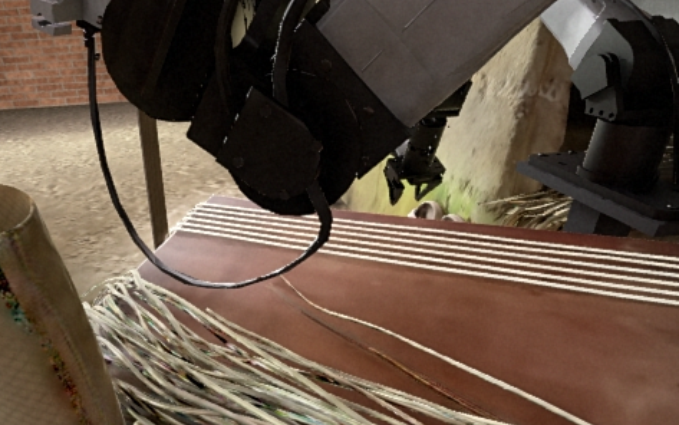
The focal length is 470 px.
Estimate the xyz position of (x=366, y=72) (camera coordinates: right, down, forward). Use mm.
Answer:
(4, -46, 180)

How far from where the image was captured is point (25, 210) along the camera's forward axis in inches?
6.48

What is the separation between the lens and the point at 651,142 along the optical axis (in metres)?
0.57

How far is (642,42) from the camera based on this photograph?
568 mm

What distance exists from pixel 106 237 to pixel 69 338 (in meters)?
1.54

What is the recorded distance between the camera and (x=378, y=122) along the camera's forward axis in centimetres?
18.4

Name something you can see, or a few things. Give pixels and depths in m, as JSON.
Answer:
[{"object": "woven cylindrical basket", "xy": [5, 318], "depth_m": 0.129}]

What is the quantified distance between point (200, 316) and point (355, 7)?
0.21 m

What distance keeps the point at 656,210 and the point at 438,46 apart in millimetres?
428

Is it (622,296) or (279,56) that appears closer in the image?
(279,56)

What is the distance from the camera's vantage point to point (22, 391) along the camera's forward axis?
0.14 meters

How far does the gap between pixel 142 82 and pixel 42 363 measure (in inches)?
4.86

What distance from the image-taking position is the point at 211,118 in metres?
0.18

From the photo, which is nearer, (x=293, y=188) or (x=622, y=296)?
(x=293, y=188)

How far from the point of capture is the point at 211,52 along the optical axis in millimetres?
197

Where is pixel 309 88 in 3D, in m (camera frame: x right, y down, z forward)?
(-0.015, -0.043, 0.182)

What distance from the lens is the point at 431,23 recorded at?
175 mm
